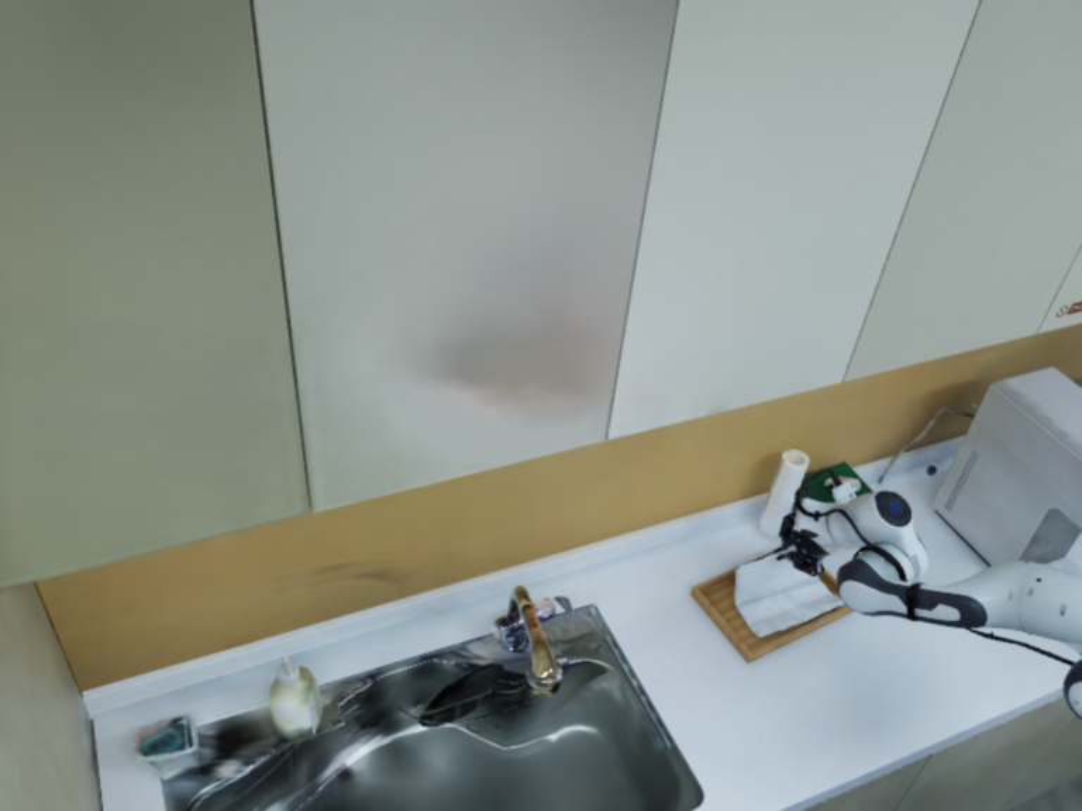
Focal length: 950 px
1. what is distance of the sponge dish at pixel (x=169, y=761) to the camera
In m, please. Answer in a sentence.
It's 1.59m away.
2. Would you mind estimating how wide the soap bottle at pixel (x=288, y=715) is in m? Tell me briefly.
Roughly 0.09m.
3. To pick up the sponge dish at pixel (x=169, y=761), how wide is it across in m? Tell me briefly.
0.11m
4. Which is closer: the soap bottle at pixel (x=288, y=715), the white paper roll at pixel (x=793, y=478)? Answer in a sentence.
The soap bottle is in front.
